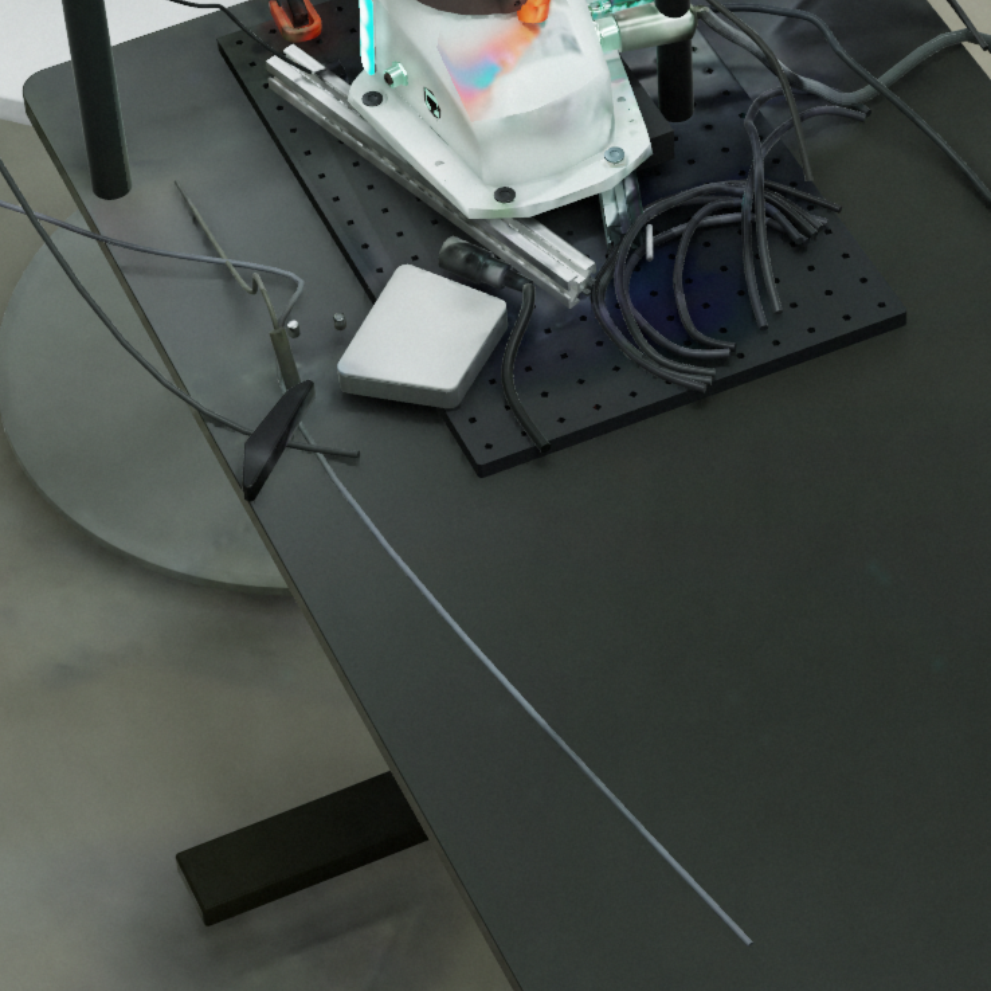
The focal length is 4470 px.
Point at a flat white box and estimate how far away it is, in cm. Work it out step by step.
Position in the image: (406, 336)
Opposite edges: (369, 312), (475, 378)
Size in pixels = sqrt((475 - 369)**2 + (378 - 312)**2) = 125 px
True size ~ 8.5 cm
Depth = focal length * true size / size in pixels = 4470 * 8.5 / 125 = 304.0 cm
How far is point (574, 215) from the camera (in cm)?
298.5
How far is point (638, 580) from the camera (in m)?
2.772
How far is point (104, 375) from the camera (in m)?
4.149
